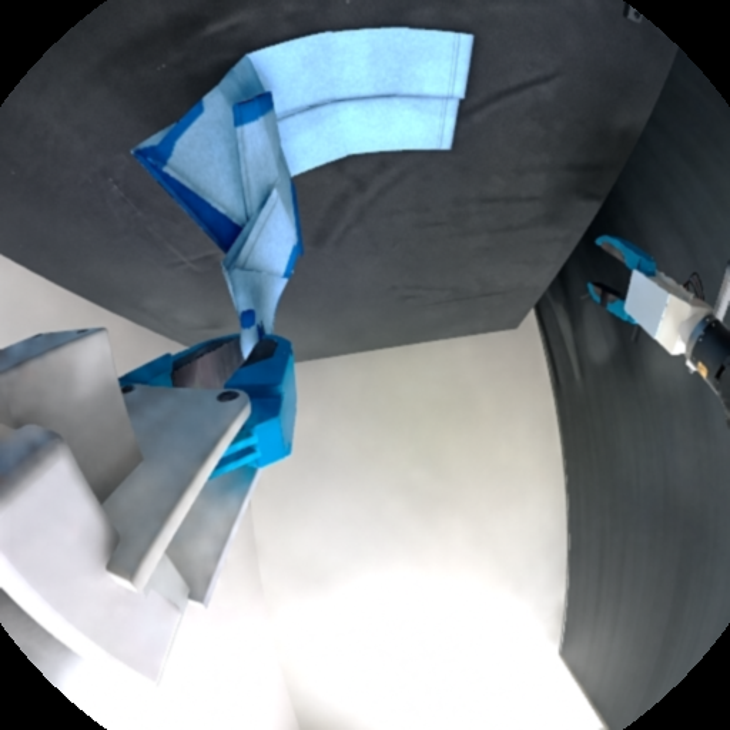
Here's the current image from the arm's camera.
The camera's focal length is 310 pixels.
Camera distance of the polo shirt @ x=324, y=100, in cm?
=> Approximately 23.1 cm
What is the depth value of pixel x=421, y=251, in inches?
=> Approximately 21.4 in
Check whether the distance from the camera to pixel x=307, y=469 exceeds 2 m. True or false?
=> False
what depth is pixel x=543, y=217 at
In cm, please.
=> Approximately 43.9 cm
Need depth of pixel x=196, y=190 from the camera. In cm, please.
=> Approximately 12.1 cm
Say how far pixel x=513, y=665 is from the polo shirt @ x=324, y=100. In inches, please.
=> Approximately 63.3 in
